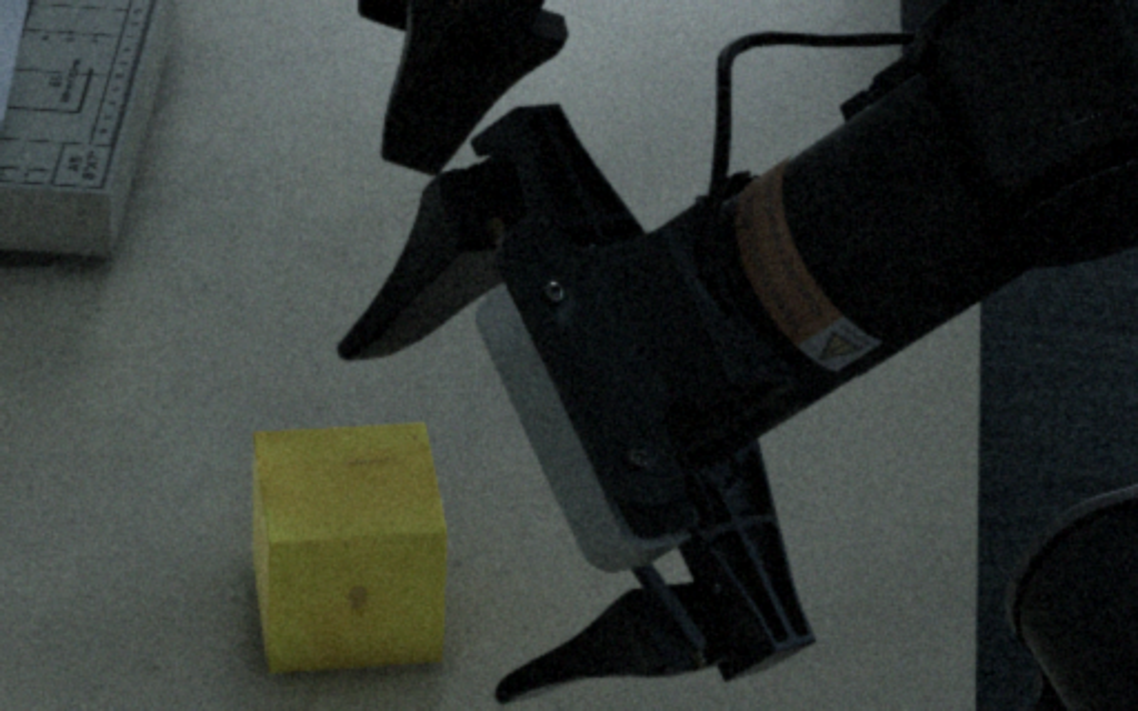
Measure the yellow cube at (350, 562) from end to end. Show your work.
Actual size: about 8.3 cm
Endpoints: (343, 426), (356, 666)
Size in the image = sqrt((356 - 343)^2 + (666 - 426)^2) = 240 px
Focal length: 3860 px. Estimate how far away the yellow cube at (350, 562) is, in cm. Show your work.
Distance from the camera = focal length * actual size / size in the image = 3860 * 8.3 / 240 = 133.5 cm
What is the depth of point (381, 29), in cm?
165.4
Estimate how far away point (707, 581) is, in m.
1.01
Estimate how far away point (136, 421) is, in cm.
142.9
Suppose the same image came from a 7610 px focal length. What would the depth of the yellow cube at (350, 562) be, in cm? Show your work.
Distance from the camera = focal length * actual size / size in the image = 7610 * 8.3 / 240 = 263.2 cm
